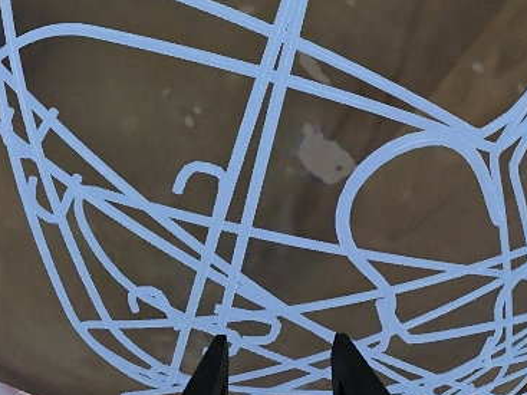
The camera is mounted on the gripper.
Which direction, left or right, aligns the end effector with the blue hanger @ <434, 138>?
right
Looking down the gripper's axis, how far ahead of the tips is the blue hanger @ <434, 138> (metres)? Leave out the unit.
0.023
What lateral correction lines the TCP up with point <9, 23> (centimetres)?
10.9 to the left
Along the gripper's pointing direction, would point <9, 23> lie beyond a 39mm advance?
Yes
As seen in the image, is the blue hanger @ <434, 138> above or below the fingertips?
Above
